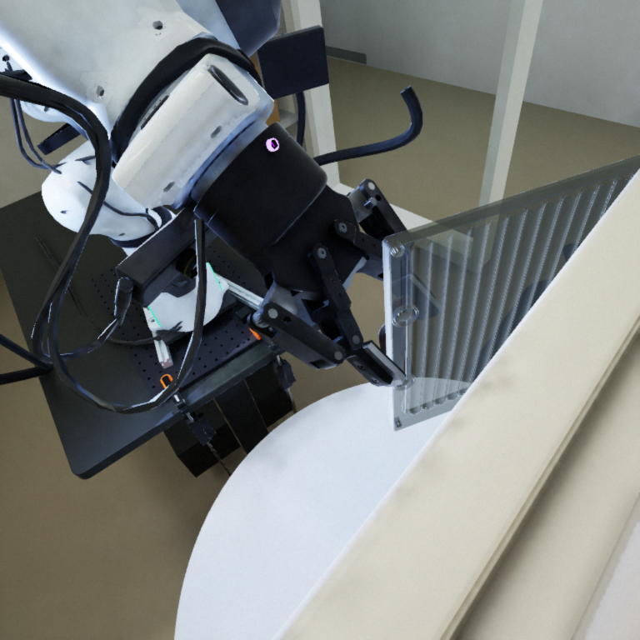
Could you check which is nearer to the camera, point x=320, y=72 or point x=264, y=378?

Point x=320, y=72.

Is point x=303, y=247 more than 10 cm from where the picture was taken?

Yep.

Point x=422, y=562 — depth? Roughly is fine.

10 cm.

